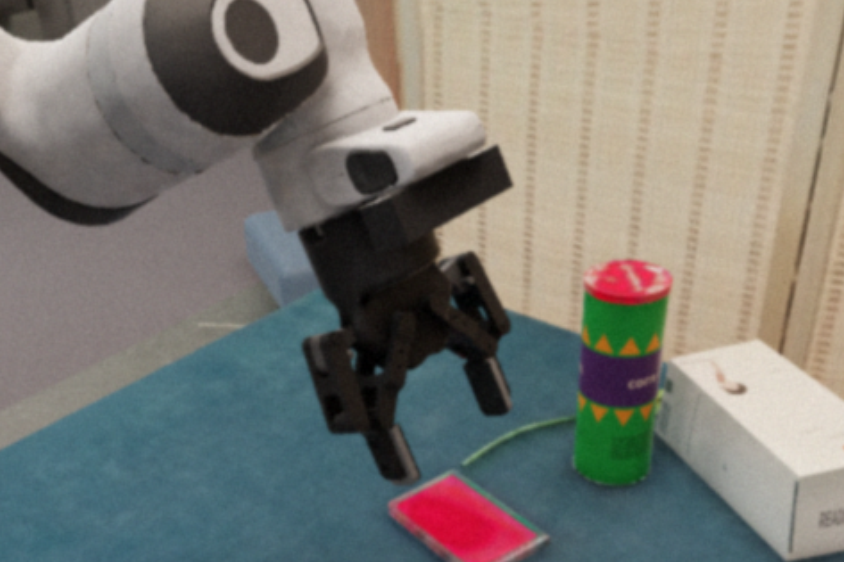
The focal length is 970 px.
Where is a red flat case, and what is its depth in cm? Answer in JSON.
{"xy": [455, 504], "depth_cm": 91.4}
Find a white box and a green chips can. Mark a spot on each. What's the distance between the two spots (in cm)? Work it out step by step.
White box: at (753, 423), depth ≈ 84.2 cm
Green chips can: at (627, 398), depth ≈ 87.5 cm
Offset in the image plane ≈ 10.0 cm
Depth offset = 87.5 - 84.2 = 3.3 cm
Straight-line distance = √(offset in the image plane² + depth offset²) = √(10.0² + 3.3²) = 10.5 cm
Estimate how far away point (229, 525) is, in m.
0.934
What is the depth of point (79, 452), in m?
1.069
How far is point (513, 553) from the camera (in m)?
0.848
